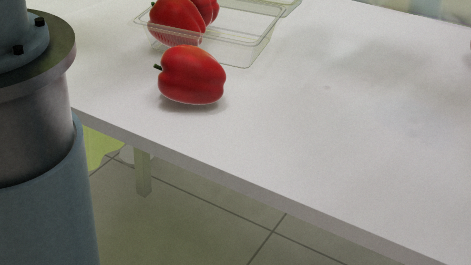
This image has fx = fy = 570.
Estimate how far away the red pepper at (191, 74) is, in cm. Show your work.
Physical span ≈ 10.5 cm
Opposite edges: (153, 67), (225, 81)
Apparent span = sqrt((225 - 153)^2 + (81 - 67)^2) = 73 px
Distance = focal length * physical span / apparent span = 570 * 10.5 / 73 = 82.0 cm
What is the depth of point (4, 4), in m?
0.50
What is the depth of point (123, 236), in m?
1.59
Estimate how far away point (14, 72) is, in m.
0.51
